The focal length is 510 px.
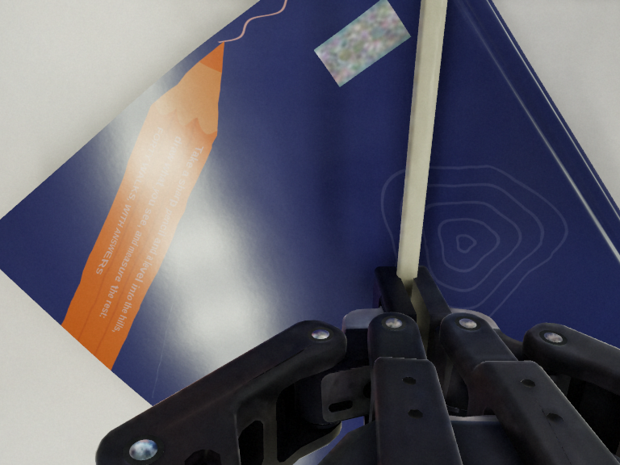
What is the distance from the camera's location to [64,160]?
213 millimetres

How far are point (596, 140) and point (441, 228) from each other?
0.088 metres

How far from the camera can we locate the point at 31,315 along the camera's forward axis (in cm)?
23.6

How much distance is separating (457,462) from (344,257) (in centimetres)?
11.0

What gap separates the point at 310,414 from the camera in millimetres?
117

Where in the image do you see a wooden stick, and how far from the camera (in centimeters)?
(420, 104), 13.5 centimeters

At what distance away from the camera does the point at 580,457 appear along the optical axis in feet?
0.247

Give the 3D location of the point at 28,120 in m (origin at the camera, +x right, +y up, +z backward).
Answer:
(-0.115, 0.046, -0.207)

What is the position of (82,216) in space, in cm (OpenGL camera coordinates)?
(-7.8, 0.5, -17.5)

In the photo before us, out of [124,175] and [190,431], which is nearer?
[190,431]

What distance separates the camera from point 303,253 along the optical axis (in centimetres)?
17.9

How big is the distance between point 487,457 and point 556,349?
4.0 cm

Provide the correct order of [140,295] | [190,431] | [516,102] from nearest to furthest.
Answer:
[190,431] → [516,102] → [140,295]

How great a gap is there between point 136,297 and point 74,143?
0.243 feet

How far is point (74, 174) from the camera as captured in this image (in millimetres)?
170

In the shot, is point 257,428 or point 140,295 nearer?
point 257,428

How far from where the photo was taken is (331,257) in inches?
7.08

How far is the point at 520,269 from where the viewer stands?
0.180m
